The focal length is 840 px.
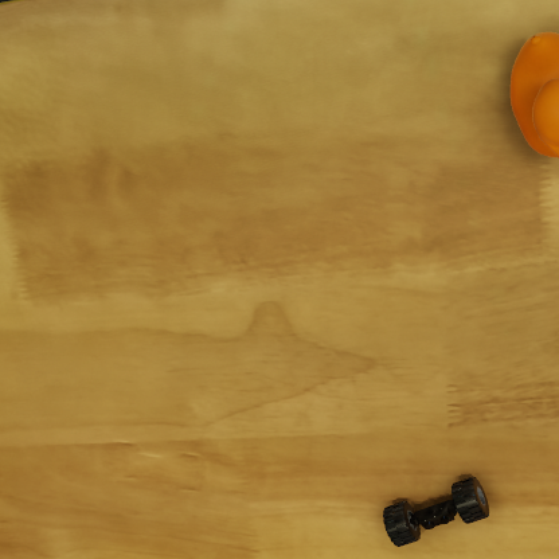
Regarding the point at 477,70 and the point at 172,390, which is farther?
the point at 172,390

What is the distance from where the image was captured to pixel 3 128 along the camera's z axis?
0.444m

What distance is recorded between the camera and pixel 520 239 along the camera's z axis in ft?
1.226

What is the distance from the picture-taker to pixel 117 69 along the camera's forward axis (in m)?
0.419

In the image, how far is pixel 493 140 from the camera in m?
0.370

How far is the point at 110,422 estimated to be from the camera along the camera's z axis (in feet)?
1.507

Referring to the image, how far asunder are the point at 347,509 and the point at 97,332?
160 millimetres

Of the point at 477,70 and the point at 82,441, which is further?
the point at 82,441

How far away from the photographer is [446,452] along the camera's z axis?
1.322 ft

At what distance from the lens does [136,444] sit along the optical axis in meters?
0.457

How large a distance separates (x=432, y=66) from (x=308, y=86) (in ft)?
0.185

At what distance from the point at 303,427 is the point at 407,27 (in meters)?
0.195

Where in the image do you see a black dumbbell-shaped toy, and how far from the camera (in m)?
(405, 518), 0.397 m

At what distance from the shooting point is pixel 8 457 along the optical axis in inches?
19.09

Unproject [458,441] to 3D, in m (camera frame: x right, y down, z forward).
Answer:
(0.087, 0.079, 0.400)

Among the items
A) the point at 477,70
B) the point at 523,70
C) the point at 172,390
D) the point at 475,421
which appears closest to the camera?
the point at 523,70

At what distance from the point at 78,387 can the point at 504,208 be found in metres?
0.243

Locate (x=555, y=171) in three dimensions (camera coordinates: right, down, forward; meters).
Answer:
(0.120, -0.047, 0.364)
